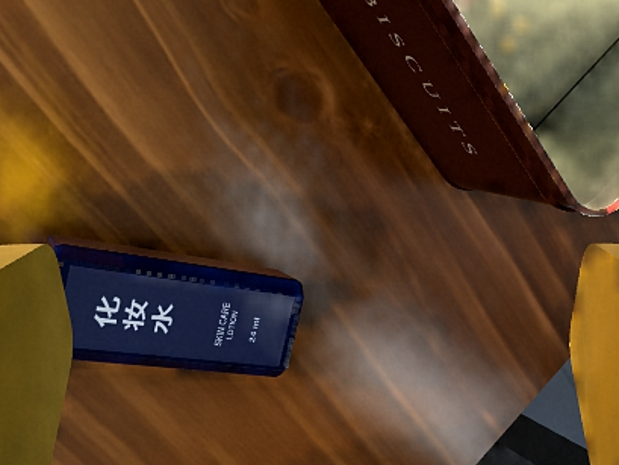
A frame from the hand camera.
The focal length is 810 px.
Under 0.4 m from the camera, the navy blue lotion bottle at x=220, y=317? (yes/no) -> Yes
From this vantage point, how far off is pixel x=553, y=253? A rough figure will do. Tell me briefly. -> Somewhere near 0.29 m.
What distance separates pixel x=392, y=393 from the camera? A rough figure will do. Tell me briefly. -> Somewhere near 0.27 m.
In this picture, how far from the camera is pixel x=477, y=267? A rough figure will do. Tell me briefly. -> 0.28 m from the camera.
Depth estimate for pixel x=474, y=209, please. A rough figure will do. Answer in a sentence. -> It's roughly 0.27 m from the lens.
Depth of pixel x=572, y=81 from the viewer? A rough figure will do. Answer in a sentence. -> Its depth is about 0.28 m.
